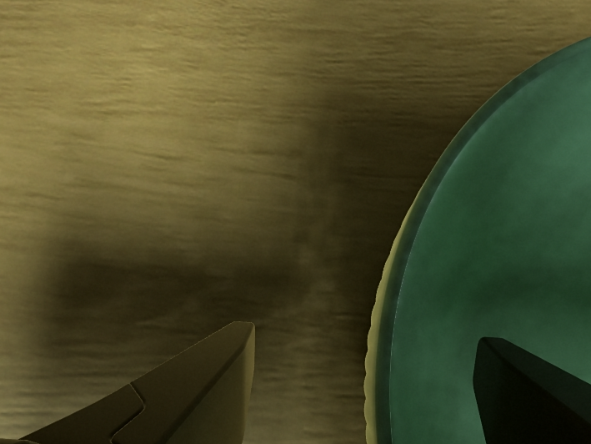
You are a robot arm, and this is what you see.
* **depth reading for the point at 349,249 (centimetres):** 16.4
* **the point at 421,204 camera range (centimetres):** 9.4
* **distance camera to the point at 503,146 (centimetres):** 13.0
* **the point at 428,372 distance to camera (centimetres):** 14.8
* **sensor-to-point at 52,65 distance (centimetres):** 16.9
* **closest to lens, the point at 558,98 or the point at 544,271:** point at 558,98
